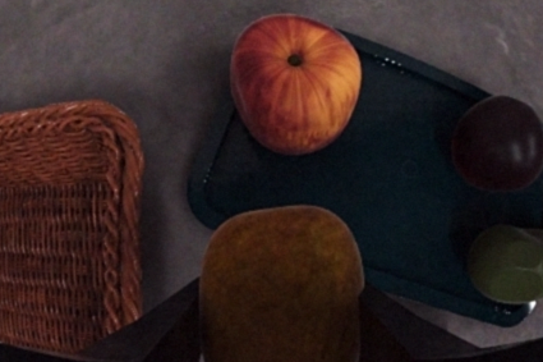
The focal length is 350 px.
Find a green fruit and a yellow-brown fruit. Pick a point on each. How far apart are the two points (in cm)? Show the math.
Green fruit: at (529, 266), depth ≈ 15.5 cm
Yellow-brown fruit: at (308, 348), depth ≈ 8.9 cm
Gap across the image ≈ 13.6 cm
Depth gap = 15.5 - 8.9 = 6.6 cm
Straight-line distance = √(gap across the image² + depth gap²) = √(13.6² + 6.6²) = 15.1 cm
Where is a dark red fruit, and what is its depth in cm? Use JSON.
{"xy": [495, 145], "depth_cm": 16.5}
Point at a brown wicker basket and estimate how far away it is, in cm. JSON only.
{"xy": [54, 145], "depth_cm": 18.4}
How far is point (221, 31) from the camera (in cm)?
24.1
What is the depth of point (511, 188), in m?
0.18
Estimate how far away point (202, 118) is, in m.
0.23
